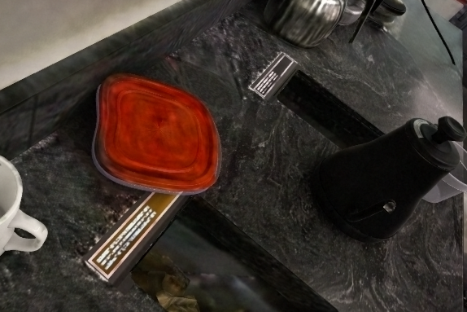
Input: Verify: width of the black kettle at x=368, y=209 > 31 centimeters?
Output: No
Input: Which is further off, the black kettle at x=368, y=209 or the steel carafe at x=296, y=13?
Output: The steel carafe, it's more distant.
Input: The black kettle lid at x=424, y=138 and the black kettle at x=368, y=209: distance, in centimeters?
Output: I'd say 12.3 centimeters.
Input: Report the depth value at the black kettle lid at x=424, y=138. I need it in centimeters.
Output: Approximately 48.7 centimeters.
